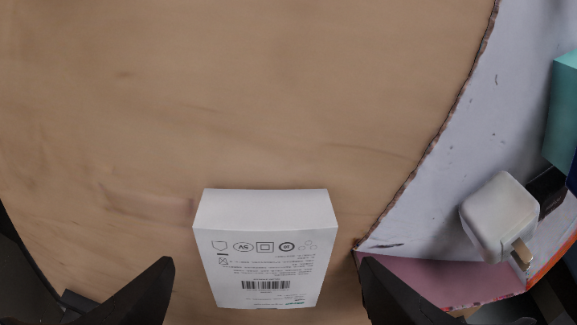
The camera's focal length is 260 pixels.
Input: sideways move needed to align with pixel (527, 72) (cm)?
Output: Right by 14.2cm
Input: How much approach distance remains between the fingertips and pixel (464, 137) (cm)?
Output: 1.9cm
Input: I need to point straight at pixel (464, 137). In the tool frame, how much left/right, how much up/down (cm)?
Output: Right by 10.0cm / up by 5.5cm
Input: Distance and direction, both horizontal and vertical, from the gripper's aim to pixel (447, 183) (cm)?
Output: Right by 9.9cm / up by 2.7cm
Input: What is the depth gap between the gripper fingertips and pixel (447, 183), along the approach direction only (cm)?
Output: 2.3cm
